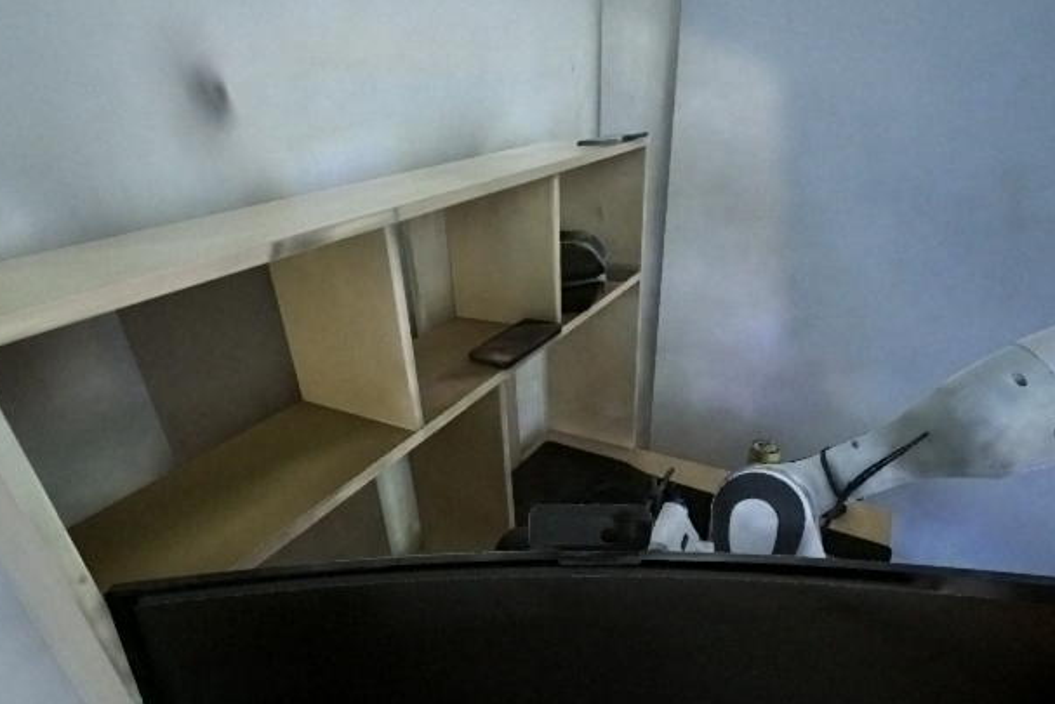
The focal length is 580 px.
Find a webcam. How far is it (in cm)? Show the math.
Position in the image: (572, 539)
Edge pixels: (528, 534), (651, 534)
Size in the image = 651 - 528 = 123 px
Real size ~ 8.9 cm
Depth = focal length * real size / size in the image = 580 * 8.9 / 123 = 42.0 cm
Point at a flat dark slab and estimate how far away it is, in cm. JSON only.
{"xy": [496, 350], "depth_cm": 92.8}
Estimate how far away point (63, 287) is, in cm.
42.4
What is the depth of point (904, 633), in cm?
42.4
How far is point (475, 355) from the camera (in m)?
0.921
